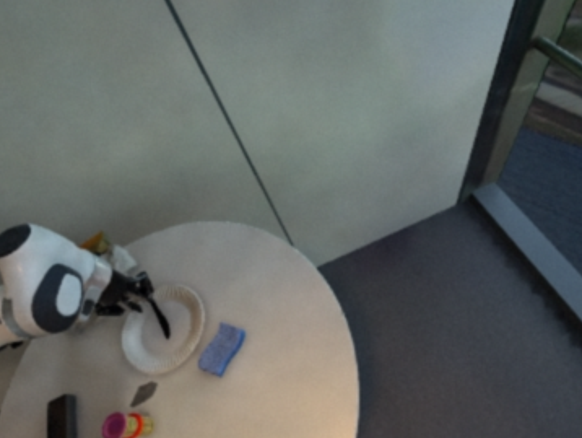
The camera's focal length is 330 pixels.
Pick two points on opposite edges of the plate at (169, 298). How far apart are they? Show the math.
True size: about 22.6 cm
Edge pixels: (129, 362), (197, 294)
Size in pixels = sqrt((197 - 129)^2 + (362 - 294)^2) = 96 px
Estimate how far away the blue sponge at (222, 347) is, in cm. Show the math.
True size: about 11.3 cm
Edge pixels: (208, 371), (235, 327)
Size in pixels = sqrt((235 - 208)^2 + (371 - 327)^2) = 52 px
Depth = focal length * true size / size in pixels = 330 * 11.3 / 52 = 71.7 cm
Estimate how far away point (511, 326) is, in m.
1.665
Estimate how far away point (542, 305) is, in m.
1.677
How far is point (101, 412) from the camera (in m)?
0.781
